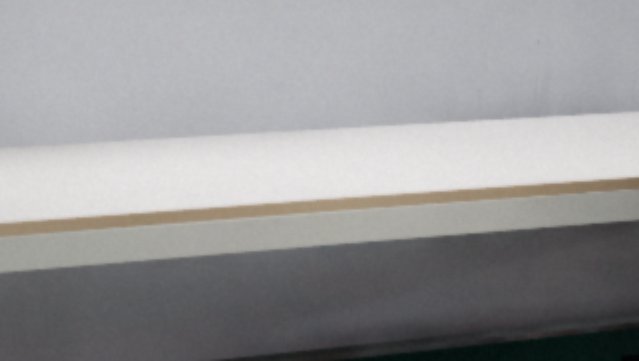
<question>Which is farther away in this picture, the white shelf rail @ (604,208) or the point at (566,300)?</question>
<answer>point at (566,300)</answer>
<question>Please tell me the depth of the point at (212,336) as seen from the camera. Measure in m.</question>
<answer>1.155</answer>
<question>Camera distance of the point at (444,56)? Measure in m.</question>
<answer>1.088</answer>
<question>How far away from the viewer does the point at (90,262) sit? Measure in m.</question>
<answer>0.645</answer>
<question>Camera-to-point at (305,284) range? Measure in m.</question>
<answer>1.155</answer>
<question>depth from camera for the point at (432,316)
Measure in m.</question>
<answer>1.210</answer>
